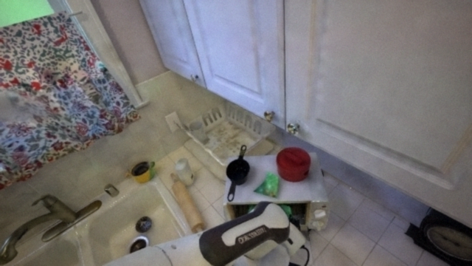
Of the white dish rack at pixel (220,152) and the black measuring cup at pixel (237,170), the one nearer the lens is the black measuring cup.
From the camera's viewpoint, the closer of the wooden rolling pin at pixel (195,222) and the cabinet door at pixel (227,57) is the cabinet door.
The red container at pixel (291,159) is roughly 11 centimetres across.
